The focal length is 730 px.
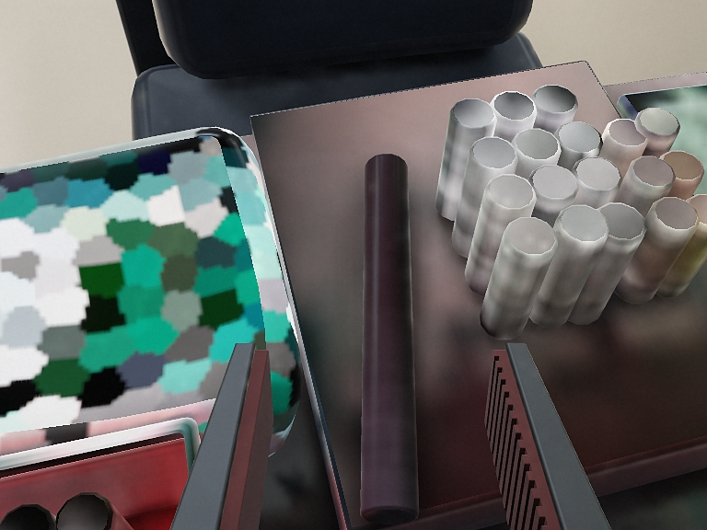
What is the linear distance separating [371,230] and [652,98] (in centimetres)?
14.1

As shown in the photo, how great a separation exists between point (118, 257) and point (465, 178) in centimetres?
11.8

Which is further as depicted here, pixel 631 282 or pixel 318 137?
pixel 318 137

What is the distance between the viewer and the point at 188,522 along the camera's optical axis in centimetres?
12.1

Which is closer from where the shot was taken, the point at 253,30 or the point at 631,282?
the point at 631,282

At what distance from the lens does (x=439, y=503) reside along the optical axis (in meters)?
0.216

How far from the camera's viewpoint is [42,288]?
0.778 feet

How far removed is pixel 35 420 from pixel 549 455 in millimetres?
152

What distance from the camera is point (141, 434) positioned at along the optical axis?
0.207m

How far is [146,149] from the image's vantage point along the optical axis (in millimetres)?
267

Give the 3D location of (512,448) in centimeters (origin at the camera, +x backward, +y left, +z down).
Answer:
(-14.4, -3.1, 3.6)

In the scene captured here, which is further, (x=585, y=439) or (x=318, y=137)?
(x=318, y=137)

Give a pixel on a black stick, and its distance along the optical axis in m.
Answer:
[399,475], 0.204 m

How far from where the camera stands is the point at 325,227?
27.5cm

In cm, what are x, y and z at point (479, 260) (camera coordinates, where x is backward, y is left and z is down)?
(-24.3, -4.2, -0.1)

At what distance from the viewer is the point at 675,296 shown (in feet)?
0.842

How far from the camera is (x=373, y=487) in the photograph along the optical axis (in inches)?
8.01

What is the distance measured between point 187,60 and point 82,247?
48.7cm
